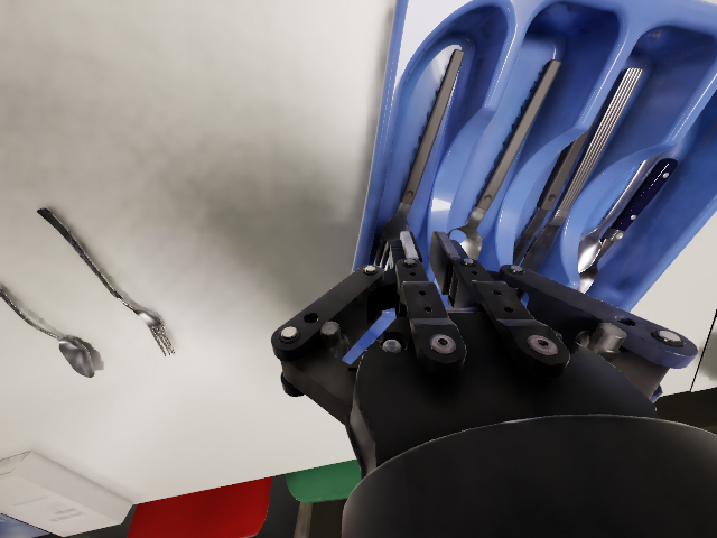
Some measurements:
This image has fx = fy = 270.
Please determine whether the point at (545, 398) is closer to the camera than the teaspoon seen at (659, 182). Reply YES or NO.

YES

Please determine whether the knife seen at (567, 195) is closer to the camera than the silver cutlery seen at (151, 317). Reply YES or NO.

YES

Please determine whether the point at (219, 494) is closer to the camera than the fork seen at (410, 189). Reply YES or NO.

NO

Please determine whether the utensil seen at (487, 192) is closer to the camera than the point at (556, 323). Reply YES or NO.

NO

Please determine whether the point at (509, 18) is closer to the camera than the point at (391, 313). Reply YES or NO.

YES

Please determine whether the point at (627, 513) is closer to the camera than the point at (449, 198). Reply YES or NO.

YES

